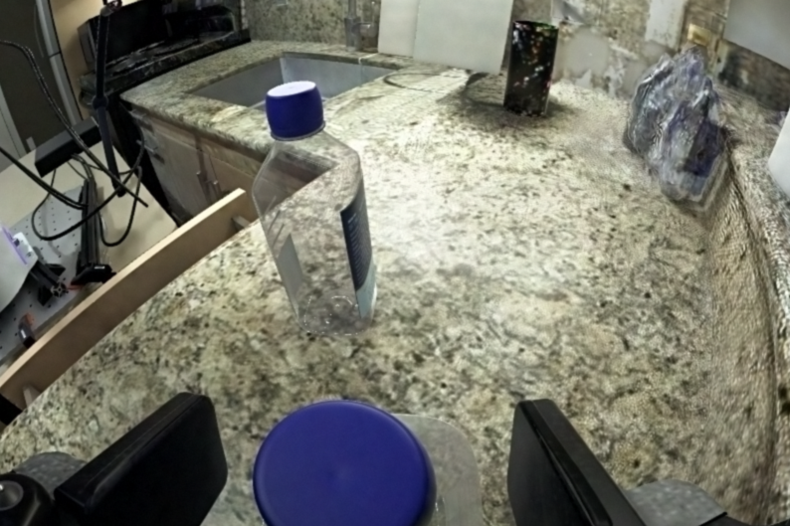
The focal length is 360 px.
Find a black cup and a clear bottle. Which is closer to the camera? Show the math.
Black cup: at (529, 84), depth ≈ 54.5 cm
Clear bottle: at (335, 300), depth ≈ 23.6 cm
Compare the depths: 23.6 < 54.5
Answer: clear bottle
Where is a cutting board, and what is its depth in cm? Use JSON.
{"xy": [476, 16], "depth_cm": 74.2}
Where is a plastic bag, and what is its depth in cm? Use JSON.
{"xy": [690, 132], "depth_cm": 34.4}
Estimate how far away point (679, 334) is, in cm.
24.9
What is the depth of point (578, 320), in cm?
27.3
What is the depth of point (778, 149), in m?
0.235
